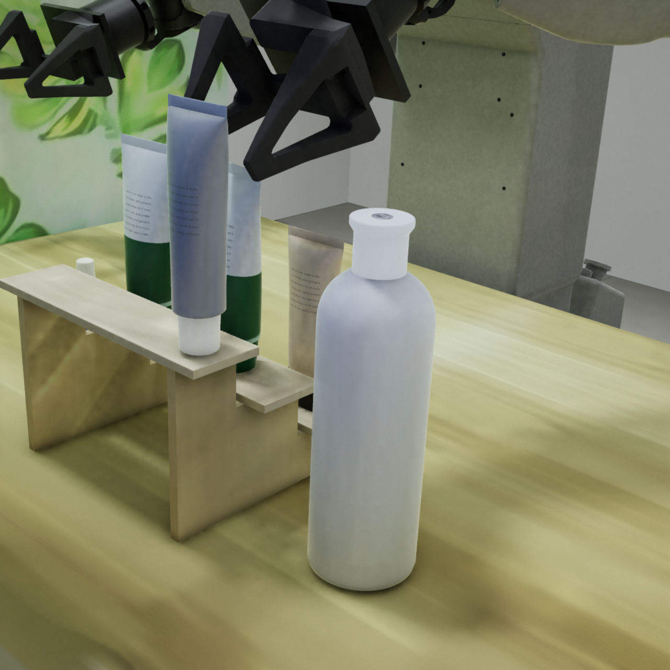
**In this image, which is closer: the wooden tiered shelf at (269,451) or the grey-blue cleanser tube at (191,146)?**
grey-blue cleanser tube

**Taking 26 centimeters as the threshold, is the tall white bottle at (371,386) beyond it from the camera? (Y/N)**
Y

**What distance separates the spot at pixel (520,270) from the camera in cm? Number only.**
108.5

